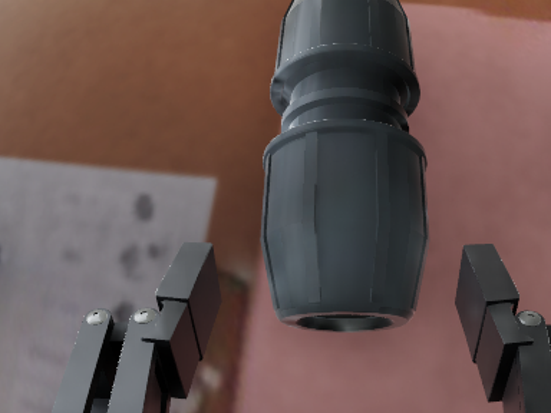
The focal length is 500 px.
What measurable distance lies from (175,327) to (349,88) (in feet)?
0.25

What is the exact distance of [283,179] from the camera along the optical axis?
0.12 metres

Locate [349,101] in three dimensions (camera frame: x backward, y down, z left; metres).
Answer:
(-0.127, -0.028, -0.019)

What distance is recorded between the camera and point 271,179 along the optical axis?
0.13m

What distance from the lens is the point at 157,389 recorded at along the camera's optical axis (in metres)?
0.09

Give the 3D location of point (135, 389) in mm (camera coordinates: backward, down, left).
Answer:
(-79, 31, 24)

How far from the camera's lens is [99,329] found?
0.09 metres

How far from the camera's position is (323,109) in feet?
0.42

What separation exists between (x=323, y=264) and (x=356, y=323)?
0.03 m

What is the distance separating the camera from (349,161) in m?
0.12

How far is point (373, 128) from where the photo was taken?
4.63 inches

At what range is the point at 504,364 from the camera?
82 mm

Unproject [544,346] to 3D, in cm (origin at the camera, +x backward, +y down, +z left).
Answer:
(-7.8, 2.7, -4.7)

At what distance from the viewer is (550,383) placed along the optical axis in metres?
0.07
